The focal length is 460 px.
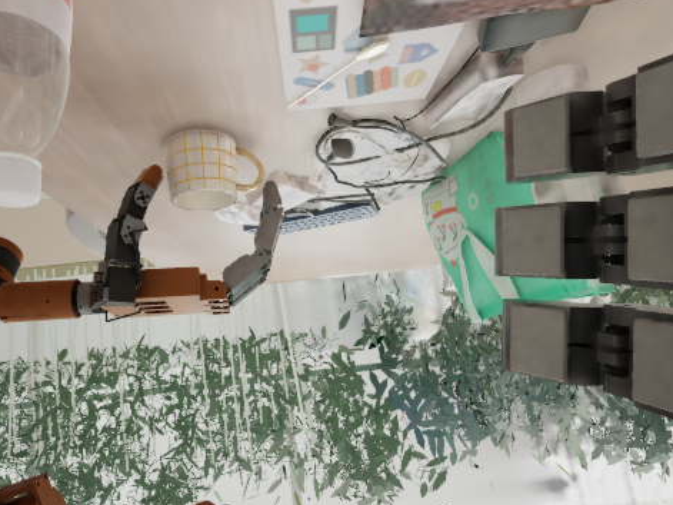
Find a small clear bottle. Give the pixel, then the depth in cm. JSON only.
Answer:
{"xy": [9, 55], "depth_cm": 21.9}

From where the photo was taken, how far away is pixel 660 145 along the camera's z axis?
0.477ft

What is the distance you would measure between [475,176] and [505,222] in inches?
20.97

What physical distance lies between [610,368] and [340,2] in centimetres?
32.8

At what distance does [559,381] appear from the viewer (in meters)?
0.176

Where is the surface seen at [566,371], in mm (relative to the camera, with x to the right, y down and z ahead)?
(83, 43, 174)

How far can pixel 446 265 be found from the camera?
822mm

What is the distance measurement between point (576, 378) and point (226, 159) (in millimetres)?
457

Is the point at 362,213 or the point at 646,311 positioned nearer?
the point at 646,311

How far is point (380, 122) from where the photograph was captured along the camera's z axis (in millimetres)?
574

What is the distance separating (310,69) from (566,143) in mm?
333

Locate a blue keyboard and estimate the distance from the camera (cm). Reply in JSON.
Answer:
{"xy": [295, 225], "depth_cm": 95.3}

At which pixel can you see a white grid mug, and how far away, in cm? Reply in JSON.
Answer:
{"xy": [206, 152], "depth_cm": 52.6}

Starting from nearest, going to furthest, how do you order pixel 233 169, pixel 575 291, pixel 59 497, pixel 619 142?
pixel 619 142 → pixel 233 169 → pixel 575 291 → pixel 59 497

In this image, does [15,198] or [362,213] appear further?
[362,213]

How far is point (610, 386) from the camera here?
170 mm

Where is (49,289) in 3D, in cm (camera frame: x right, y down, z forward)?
(-35.3, 4.5, 52.8)

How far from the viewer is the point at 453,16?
1.191ft

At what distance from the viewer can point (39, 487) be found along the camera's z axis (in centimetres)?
68.9

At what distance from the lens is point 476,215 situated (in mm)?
695
